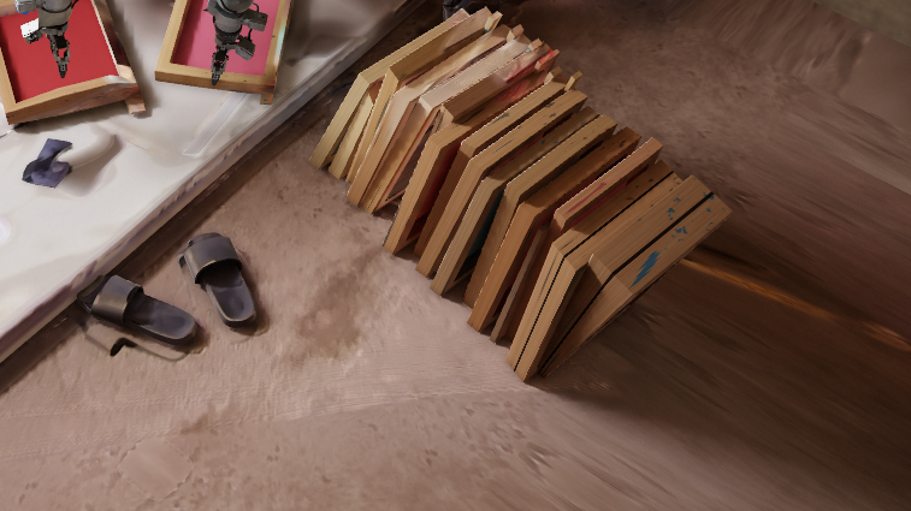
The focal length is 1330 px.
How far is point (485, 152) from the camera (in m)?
2.75
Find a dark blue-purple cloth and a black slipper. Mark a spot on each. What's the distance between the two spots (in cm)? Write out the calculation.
Dark blue-purple cloth: pixel (49, 177), depth ≈ 318.3 cm
Black slipper: pixel (105, 292), depth ≈ 297.9 cm
Gap in the image plane ≈ 30.3 cm
Depth gap = 318.3 − 297.9 = 20.4 cm
Distance = √(gap in the image plane² + depth gap²) = √(30.3² + 20.4²) = 36.5 cm
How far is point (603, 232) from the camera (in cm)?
264.7
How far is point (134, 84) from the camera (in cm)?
333.0
